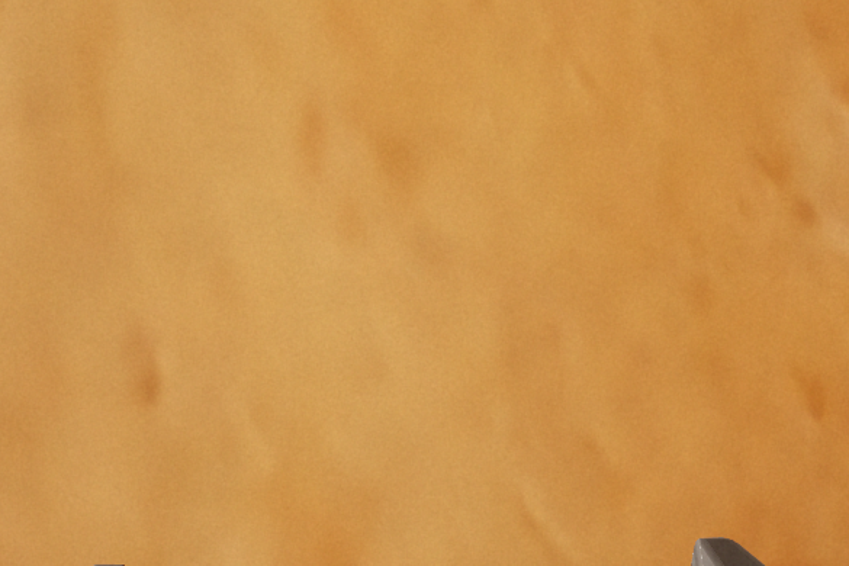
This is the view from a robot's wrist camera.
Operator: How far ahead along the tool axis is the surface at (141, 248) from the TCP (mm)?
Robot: The surface at (141, 248) is 103 mm ahead.
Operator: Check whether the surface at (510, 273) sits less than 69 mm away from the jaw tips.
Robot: Nope.
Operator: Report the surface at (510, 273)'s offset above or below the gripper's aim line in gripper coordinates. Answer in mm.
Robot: Shift 43 mm down.
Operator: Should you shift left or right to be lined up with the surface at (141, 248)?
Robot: left
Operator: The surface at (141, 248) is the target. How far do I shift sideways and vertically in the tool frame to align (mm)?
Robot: Move the gripper 41 mm left and 22 mm down.
